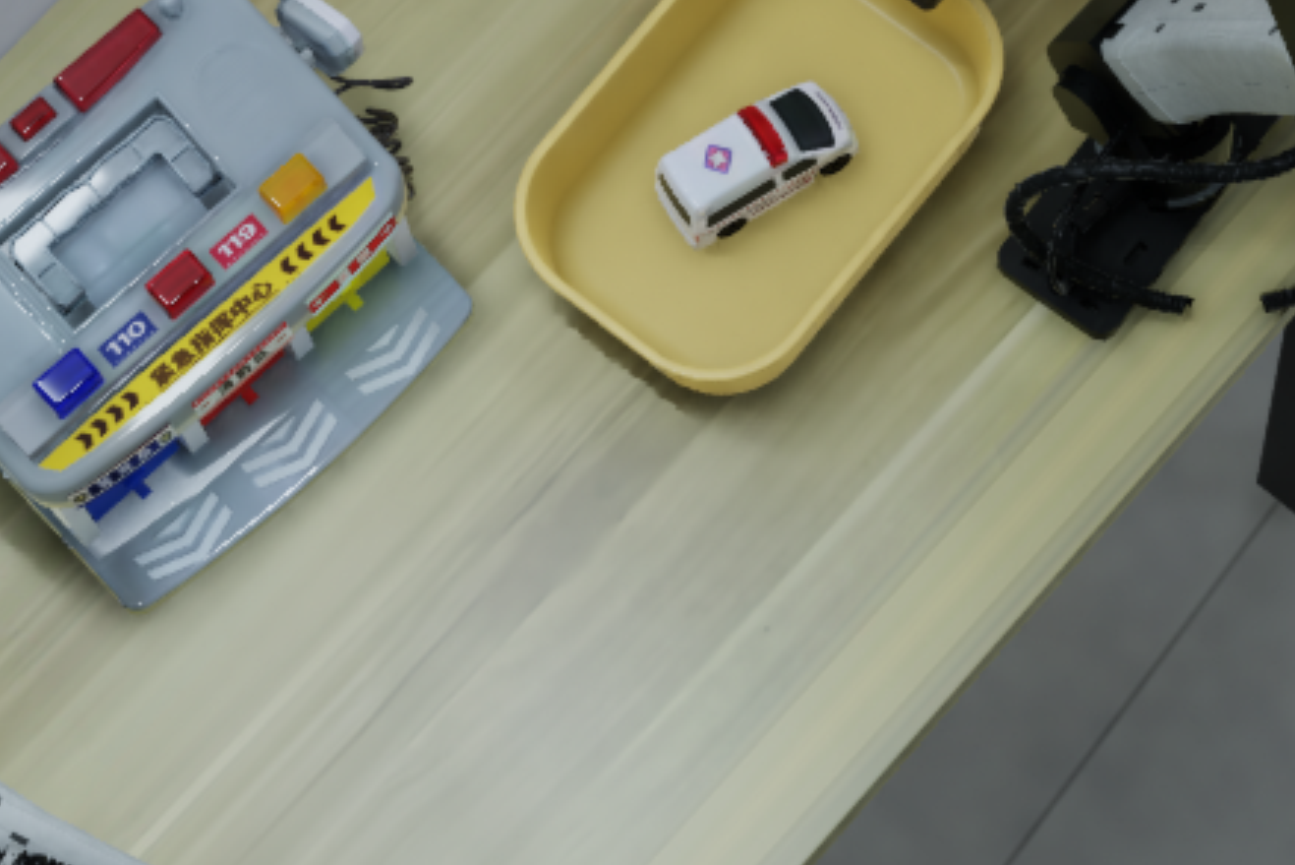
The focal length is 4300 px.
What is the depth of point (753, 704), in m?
2.045
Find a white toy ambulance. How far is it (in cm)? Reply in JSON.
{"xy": [789, 134], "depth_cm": 211.4}
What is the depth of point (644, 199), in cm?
214.9
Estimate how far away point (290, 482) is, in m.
2.100
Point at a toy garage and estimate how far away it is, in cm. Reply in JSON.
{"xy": [240, 270], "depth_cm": 201.6}
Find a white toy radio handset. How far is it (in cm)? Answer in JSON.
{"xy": [311, 28], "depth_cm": 206.1}
